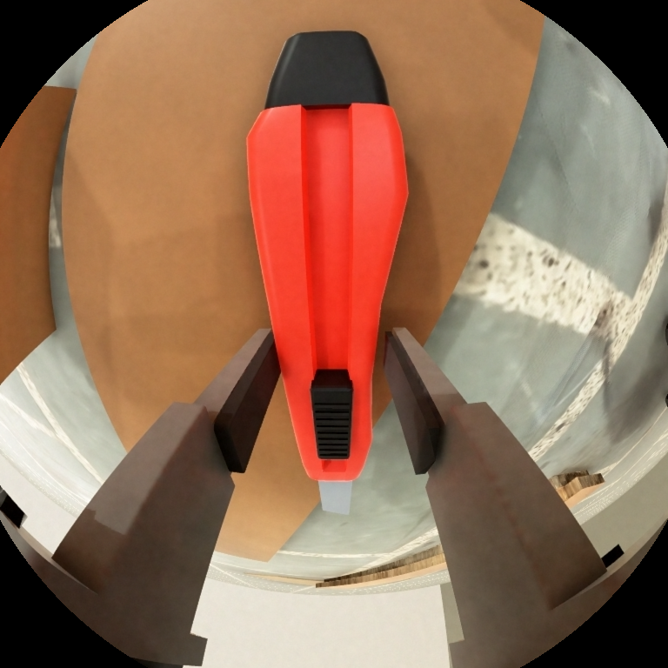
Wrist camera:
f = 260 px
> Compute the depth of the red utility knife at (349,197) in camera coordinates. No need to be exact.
The estimated depth of the red utility knife at (349,197) from the camera is 5 cm.
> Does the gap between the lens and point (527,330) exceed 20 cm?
No.
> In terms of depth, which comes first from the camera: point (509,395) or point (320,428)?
In the depth comparison of point (509,395) and point (320,428), the closer one is point (320,428).
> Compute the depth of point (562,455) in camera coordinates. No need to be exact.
Point (562,455) has a depth from the camera of 24 cm.
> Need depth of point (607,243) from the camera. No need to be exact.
The z-distance from the camera to point (607,243) is 10 cm.
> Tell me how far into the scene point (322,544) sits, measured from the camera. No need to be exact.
Point (322,544) has a depth from the camera of 38 cm.
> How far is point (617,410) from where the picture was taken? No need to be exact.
Seen from the camera, point (617,410) lies at a depth of 20 cm.
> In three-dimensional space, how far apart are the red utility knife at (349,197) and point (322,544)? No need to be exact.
The distance from the red utility knife at (349,197) to point (322,544) is 53 cm.
